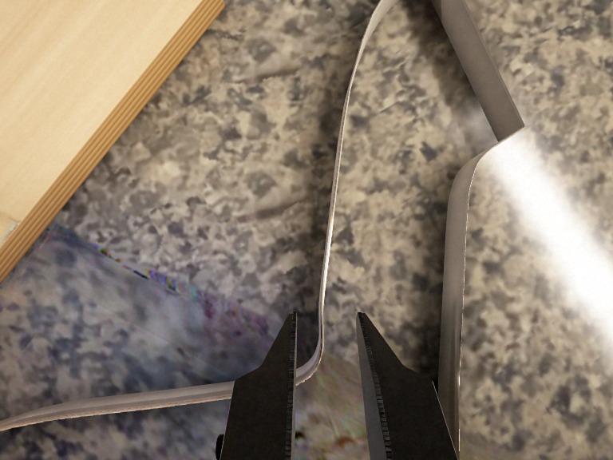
farther item, point (247,392) vs point (547,150)	point (547,150)
line length point (450,455) to point (366,378)	3 cm
point (366,378) z-depth	11 cm
direct distance point (547,150)–point (475,304)	6 cm
